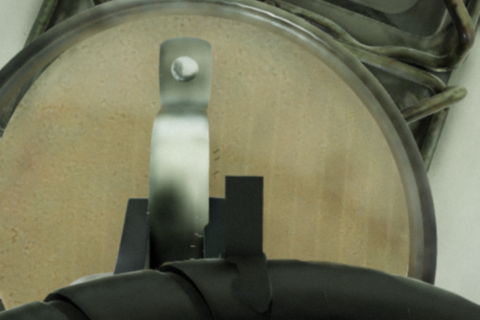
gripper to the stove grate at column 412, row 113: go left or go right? right
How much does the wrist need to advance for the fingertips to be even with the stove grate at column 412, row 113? roughly 0.093 m
